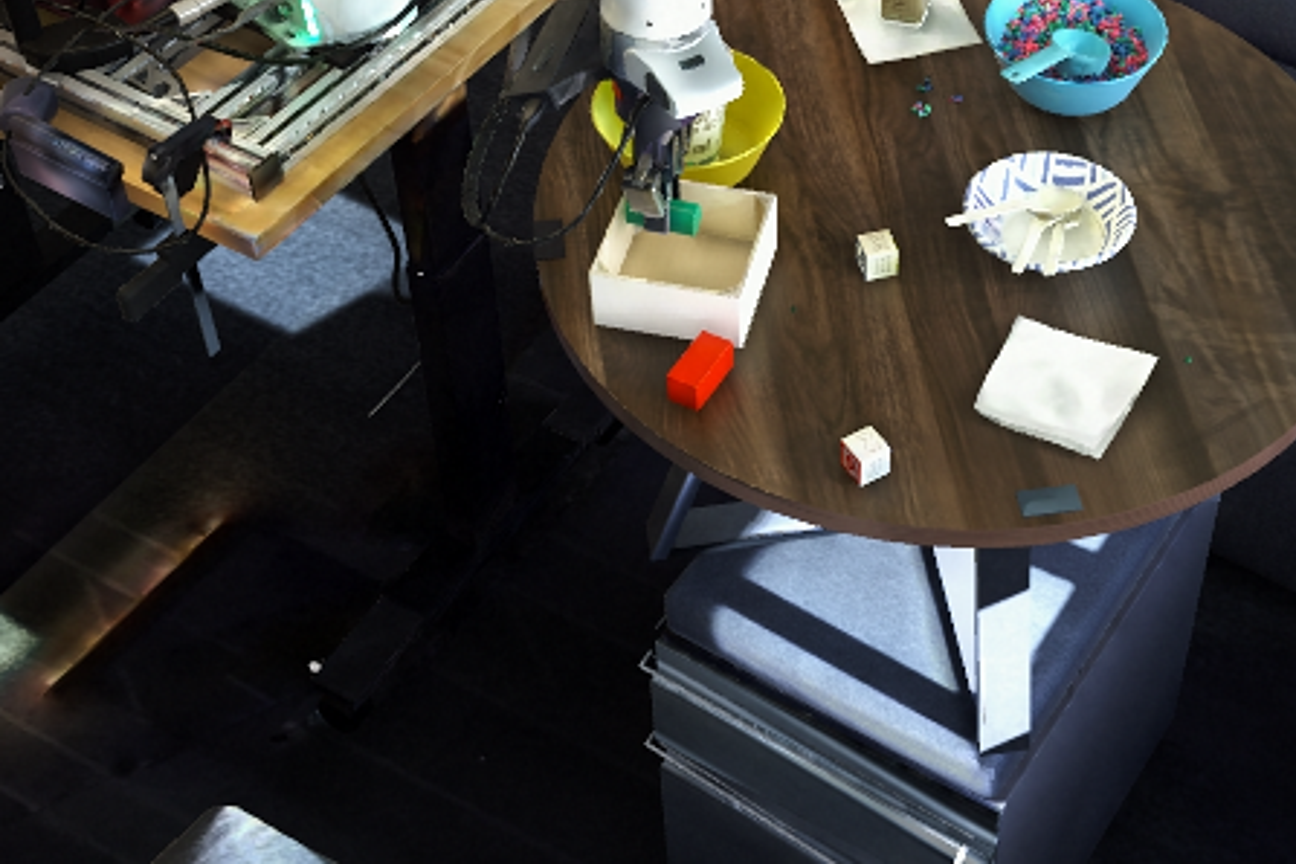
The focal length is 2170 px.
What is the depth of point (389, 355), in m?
3.265
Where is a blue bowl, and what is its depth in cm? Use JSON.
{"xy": [1045, 94], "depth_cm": 205.6}
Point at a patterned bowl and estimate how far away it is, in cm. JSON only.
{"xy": [1106, 233], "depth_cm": 196.4}
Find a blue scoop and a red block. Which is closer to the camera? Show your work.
Blue scoop: pixel (1082, 50), depth ≈ 212.0 cm
Red block: pixel (694, 363), depth ≈ 180.4 cm
Depths: 180.4 < 212.0
Closer: red block
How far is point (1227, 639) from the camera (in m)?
2.952
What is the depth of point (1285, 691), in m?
2.895
